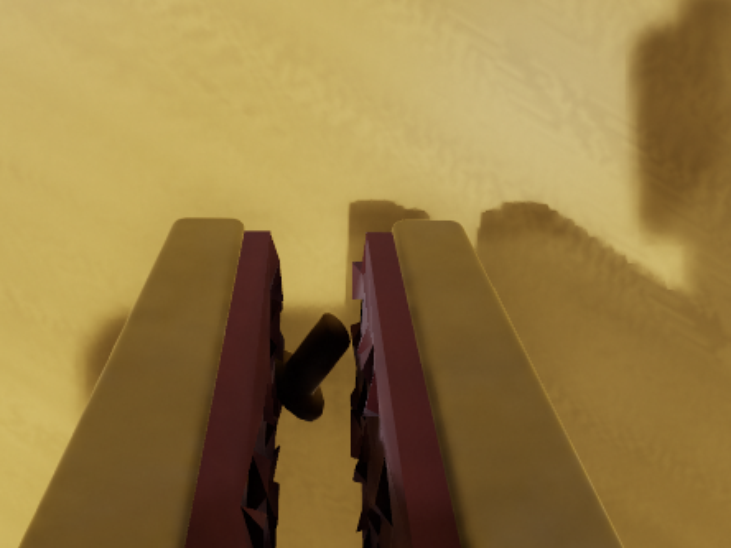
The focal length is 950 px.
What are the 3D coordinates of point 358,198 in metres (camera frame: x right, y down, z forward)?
(-0.001, -0.009, 0.108)

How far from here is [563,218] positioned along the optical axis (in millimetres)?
111

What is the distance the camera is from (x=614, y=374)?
119 millimetres

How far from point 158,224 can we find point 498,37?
4.3cm

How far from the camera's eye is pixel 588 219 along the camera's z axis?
0.111 meters

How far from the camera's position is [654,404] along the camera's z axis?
121 millimetres

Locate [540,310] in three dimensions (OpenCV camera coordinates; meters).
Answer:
(0.021, 0.004, 0.115)

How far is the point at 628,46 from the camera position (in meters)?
0.104

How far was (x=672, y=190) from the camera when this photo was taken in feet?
0.362

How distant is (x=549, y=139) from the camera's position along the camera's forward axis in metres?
0.107

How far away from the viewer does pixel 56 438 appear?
0.117 metres

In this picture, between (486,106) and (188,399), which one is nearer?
(188,399)

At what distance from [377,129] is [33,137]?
3.8 centimetres

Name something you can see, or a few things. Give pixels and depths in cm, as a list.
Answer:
- small black screw (307, 379): 7.2 cm

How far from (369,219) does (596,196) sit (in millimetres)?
26

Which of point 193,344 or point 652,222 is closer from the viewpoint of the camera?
point 193,344

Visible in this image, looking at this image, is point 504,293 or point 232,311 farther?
point 504,293

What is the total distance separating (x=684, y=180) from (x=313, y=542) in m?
0.065
